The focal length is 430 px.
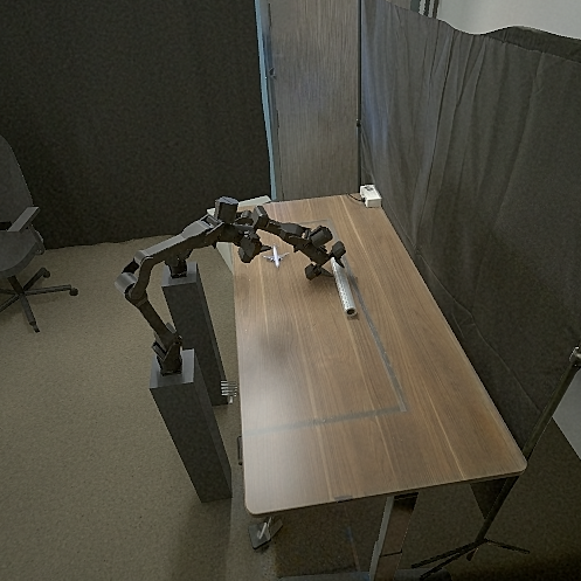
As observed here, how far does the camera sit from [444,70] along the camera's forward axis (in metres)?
1.314

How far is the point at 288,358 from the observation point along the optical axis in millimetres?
1439

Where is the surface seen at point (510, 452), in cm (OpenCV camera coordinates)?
(58.4, 43.2, 115.7)

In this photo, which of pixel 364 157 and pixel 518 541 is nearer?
pixel 518 541

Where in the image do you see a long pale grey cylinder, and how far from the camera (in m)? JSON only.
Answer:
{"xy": [343, 301], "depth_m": 1.581}

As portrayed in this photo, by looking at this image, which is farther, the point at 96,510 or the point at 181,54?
the point at 181,54

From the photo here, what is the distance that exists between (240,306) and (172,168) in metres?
1.950

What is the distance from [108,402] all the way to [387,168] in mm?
1899

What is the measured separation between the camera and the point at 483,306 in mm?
1322

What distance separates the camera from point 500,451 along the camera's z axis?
1.161 meters

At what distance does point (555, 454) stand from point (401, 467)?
1338 millimetres

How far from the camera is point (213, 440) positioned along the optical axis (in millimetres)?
1642

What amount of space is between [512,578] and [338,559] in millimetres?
669

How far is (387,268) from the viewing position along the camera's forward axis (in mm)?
1757

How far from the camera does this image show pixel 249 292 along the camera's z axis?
5.553ft

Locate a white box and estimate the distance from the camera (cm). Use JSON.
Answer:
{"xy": [369, 199], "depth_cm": 207.1}

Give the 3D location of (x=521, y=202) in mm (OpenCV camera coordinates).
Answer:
(585, -222, 1099)

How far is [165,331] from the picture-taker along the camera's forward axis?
1.313m

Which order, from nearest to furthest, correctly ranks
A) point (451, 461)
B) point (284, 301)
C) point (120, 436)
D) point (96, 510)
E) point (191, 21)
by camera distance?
point (451, 461), point (284, 301), point (96, 510), point (120, 436), point (191, 21)
